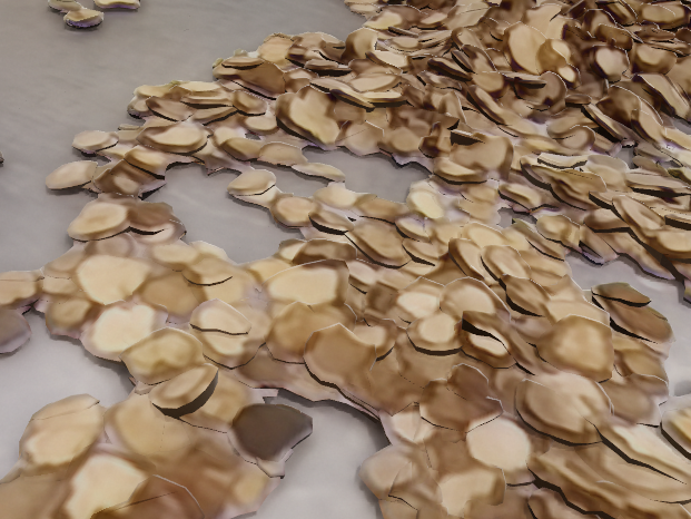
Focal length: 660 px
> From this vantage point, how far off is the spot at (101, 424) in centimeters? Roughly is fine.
13 centimeters
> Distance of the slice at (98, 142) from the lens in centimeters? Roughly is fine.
21 centimeters
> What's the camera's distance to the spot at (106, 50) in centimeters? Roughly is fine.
26 centimeters
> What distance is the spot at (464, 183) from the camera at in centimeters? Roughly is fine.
22 centimeters
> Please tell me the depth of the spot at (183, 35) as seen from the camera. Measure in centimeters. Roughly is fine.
29 centimeters
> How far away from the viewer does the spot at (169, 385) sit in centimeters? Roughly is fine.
14 centimeters
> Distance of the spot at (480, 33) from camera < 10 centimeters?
No
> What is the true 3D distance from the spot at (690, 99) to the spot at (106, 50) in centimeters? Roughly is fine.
26 centimeters
